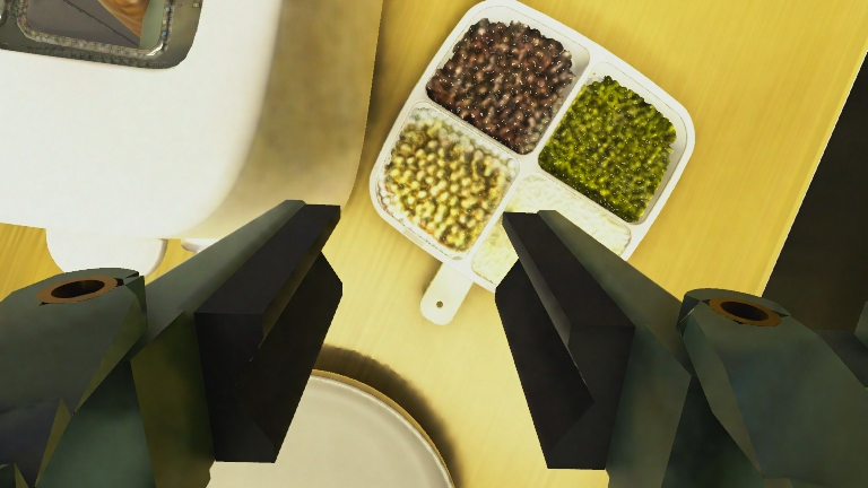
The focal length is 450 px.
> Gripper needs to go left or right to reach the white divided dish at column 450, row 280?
right
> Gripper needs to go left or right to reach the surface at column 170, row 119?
left
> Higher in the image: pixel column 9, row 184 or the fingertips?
pixel column 9, row 184
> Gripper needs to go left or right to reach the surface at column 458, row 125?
right
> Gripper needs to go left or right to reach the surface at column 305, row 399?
left
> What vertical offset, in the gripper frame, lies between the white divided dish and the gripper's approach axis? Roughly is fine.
8 cm down
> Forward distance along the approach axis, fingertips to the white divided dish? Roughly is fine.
16 cm
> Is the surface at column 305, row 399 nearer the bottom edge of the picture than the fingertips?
yes
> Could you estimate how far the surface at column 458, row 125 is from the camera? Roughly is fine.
28 cm
